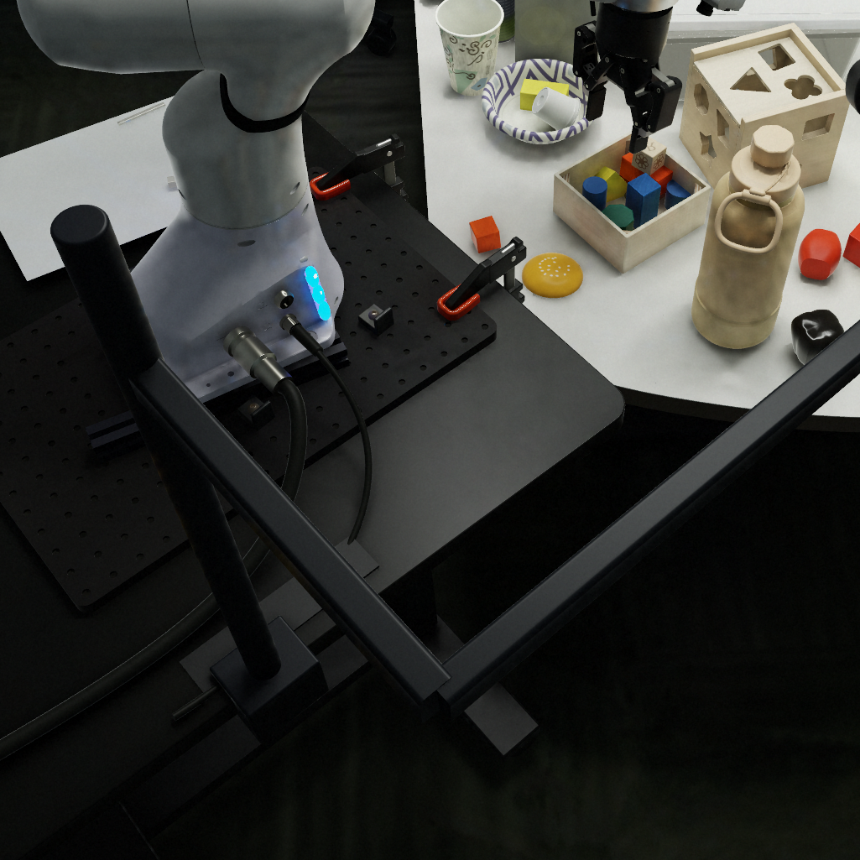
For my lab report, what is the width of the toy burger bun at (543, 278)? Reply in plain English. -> The toy burger bun at (543, 278) measures 0.07 m across.
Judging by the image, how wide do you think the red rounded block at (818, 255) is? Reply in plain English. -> The red rounded block at (818, 255) is roughly 0.05 m across.
